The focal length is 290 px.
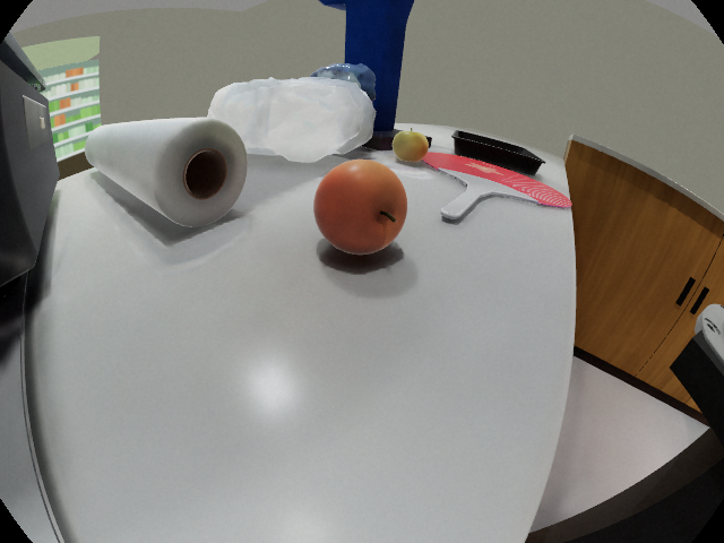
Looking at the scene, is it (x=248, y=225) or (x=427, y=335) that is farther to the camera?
(x=248, y=225)

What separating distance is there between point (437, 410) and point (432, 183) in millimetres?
251

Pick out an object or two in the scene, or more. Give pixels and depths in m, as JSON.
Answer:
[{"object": "yellow-green fruit", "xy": [414, 145], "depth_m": 0.335}, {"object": "white bag roll", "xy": [155, 166], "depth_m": 0.119}, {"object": "hand fan", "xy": [529, 191], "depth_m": 0.322}, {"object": "orange-red fruit", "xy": [367, 200], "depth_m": 0.122}, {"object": "black tray", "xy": [471, 151], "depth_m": 0.468}]

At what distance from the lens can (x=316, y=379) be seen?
0.087m

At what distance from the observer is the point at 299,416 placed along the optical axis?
0.246 feet

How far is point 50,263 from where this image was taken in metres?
0.113

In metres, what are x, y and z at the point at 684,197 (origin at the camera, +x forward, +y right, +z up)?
(0.596, 1.219, 0.280)

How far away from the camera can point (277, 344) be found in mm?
97

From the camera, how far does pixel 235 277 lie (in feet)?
0.411

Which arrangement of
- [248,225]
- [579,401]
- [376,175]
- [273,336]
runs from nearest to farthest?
[273,336] → [376,175] → [248,225] → [579,401]

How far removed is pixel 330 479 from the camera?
0.060m

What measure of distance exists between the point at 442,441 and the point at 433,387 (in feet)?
0.064

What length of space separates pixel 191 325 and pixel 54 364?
0.065m

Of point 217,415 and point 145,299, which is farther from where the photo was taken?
point 145,299

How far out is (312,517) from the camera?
0.051 m

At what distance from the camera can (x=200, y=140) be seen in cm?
13.5

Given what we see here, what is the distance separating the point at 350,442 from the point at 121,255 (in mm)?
157

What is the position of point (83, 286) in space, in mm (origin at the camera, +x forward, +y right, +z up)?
(103, -143, -8)
